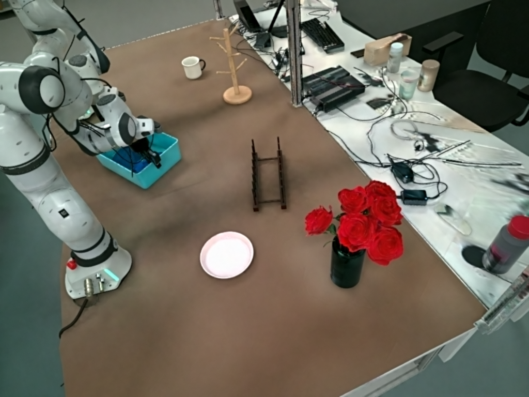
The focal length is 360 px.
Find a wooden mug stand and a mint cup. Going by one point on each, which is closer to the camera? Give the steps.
Wooden mug stand: pixel (234, 95), depth ≈ 187.2 cm
Mint cup: pixel (409, 77), depth ≈ 164.6 cm
Comparison: 164.6 < 187.2
Closer to the camera: mint cup
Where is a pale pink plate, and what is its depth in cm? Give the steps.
Location: (220, 252)
Edges: (202, 267), (251, 243)
Apparent span = sqrt((251 - 202)^2 + (267 - 243)^2) = 55 px
Actual span ≈ 18.3 cm
Distance from the camera = focal length * actual span / apparent span = 360 * 18.3 / 55 = 119.8 cm
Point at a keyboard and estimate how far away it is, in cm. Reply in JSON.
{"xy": [328, 36], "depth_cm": 211.2}
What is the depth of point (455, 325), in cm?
103.9
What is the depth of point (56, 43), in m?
1.639
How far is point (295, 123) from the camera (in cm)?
169.7
